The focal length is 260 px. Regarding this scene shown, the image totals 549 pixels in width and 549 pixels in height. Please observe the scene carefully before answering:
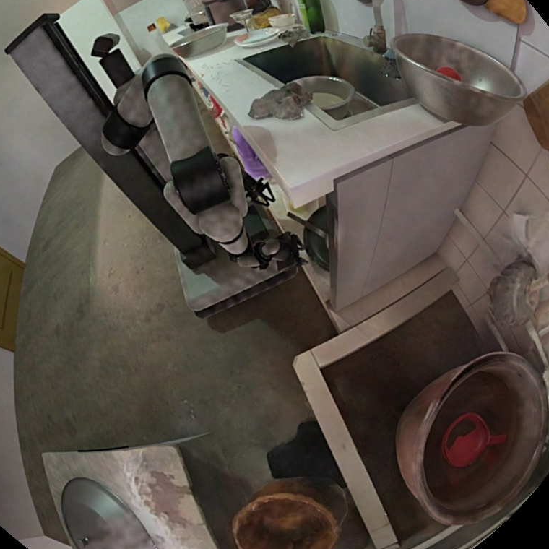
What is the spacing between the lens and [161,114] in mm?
300

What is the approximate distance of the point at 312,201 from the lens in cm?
109.0

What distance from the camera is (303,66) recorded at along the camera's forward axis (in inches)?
30.60

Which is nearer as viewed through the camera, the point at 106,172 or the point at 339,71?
the point at 106,172

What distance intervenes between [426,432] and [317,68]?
1.280 metres

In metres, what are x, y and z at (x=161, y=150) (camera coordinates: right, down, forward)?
(-0.288, -0.316, 0.559)

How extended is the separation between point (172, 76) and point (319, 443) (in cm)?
116.0

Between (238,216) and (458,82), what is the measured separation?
1.399 feet

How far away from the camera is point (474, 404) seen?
0.570 meters

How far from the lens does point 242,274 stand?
39.28 inches

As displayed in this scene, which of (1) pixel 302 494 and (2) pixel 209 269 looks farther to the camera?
(2) pixel 209 269

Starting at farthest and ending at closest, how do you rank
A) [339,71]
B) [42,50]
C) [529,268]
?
[339,71] > [529,268] > [42,50]

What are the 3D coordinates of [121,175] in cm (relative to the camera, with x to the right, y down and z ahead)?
(-42.7, -27.2, 59.2)

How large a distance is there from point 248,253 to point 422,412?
24.90 inches

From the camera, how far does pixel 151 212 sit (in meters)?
0.749

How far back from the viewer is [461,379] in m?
0.519

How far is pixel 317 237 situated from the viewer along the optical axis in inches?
42.74
